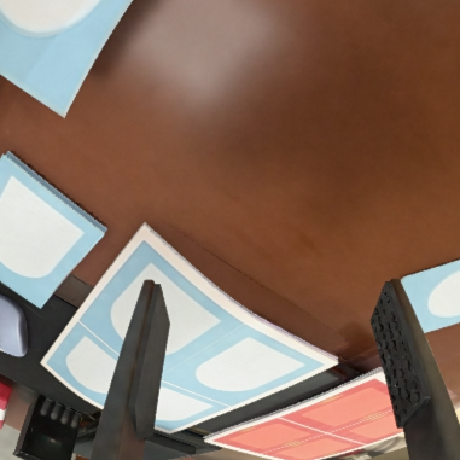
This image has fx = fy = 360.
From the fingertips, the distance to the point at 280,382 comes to 235 mm.
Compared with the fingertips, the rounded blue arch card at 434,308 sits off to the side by 168 mm to the right.
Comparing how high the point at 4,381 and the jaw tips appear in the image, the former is lower.
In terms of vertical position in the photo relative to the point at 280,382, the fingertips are further up.
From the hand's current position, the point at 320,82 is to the right.
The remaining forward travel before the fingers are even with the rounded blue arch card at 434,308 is 105 mm.
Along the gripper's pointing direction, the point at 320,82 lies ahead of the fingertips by 110 mm.
